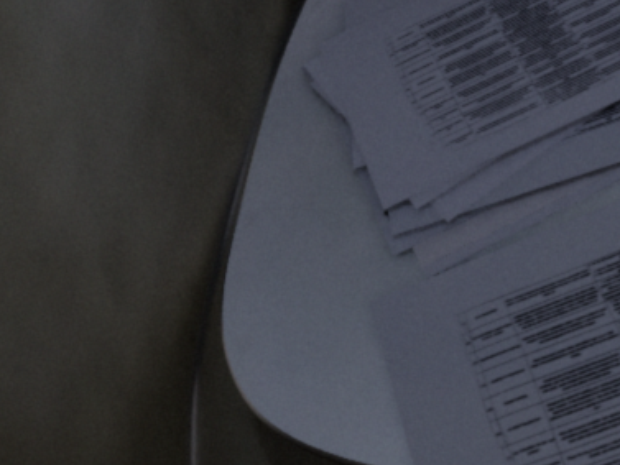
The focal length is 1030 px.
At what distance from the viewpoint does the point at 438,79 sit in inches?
30.93

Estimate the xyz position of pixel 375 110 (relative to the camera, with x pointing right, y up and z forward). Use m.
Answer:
(0.051, 0.095, 0.792)

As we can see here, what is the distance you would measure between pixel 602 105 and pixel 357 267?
201 millimetres

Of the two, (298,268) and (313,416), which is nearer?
(313,416)

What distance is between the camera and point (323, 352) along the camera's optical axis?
0.682m

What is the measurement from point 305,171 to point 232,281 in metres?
0.107

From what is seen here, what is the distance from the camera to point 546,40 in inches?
30.09

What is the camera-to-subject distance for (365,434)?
2.071ft

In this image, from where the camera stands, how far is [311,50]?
0.894 metres

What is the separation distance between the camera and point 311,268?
0.732m

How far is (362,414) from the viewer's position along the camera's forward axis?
64.1 cm

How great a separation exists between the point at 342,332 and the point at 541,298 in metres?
0.132

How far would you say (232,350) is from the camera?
715mm

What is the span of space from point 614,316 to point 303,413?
0.199 meters

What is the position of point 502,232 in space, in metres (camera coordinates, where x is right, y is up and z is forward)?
(0.127, 0.001, 0.682)
